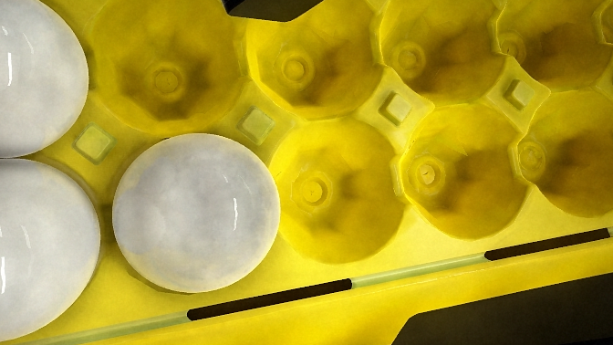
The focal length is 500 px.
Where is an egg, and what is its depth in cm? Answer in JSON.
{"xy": [190, 221], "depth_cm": 11.4}
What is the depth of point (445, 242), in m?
0.16
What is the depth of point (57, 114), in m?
0.12
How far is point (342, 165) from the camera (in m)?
0.18
